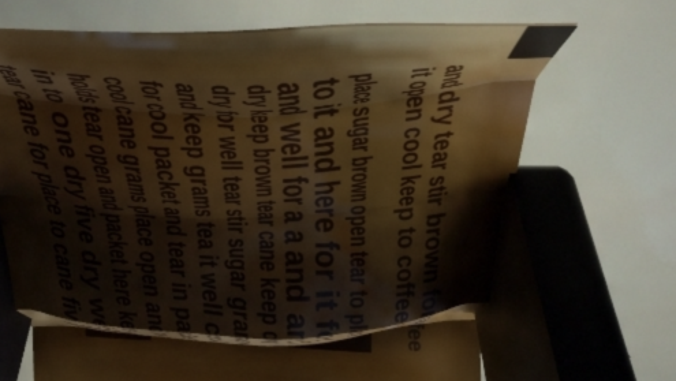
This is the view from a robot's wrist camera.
When the point at <122, 355> and the brown packet seen at <254, 200> are compared by camera distance, the farther is the point at <122, 355>.
The distance separating the brown packet seen at <254, 200> and the point at <460, 314> is roughly 3.2 centimetres.
The distance from the camera to the point at <324, 3> comes out to 16.8 centimetres.
The distance from the point at <574, 271> to the point at <122, 355> is 5.4 centimetres.
